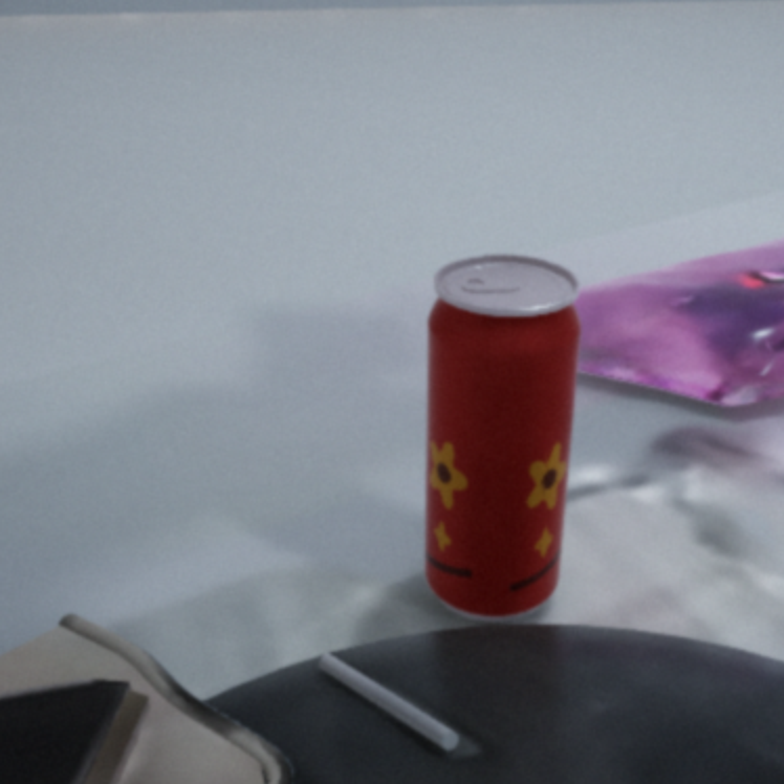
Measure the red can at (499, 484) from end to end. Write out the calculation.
True size ≈ 14.8 cm
Edges: (497, 622), (505, 253)
Size in the image = √((505 - 497)² + (622 - 253)²) = 369 px
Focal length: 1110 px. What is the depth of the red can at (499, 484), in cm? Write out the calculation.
Depth = focal length × true size / size in the image = 1110 × 14.8 / 369 = 44.5 cm
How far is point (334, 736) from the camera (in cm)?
36.0
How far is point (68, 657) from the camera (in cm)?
39.7
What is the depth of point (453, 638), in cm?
42.8
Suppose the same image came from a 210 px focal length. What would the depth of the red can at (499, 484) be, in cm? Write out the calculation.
Depth = focal length × true size / size in the image = 210 × 14.8 / 369 = 8.4 cm
